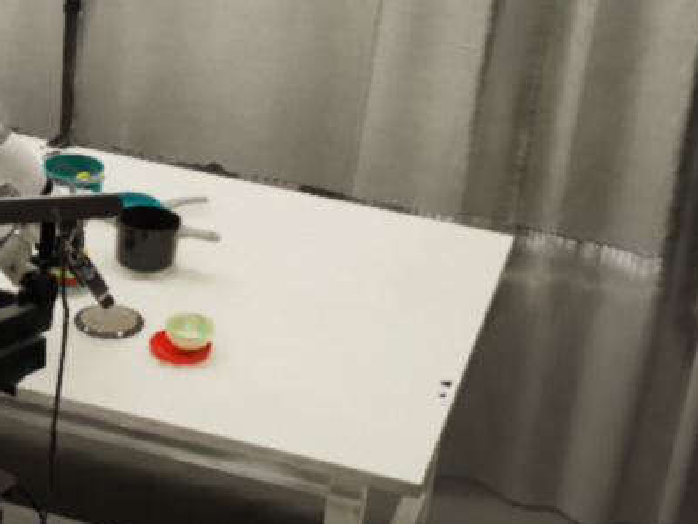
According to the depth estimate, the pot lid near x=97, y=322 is 2.5 meters from the camera.
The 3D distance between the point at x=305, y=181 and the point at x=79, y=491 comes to 0.9 meters.
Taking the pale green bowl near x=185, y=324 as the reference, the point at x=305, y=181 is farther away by 0.8 meters.
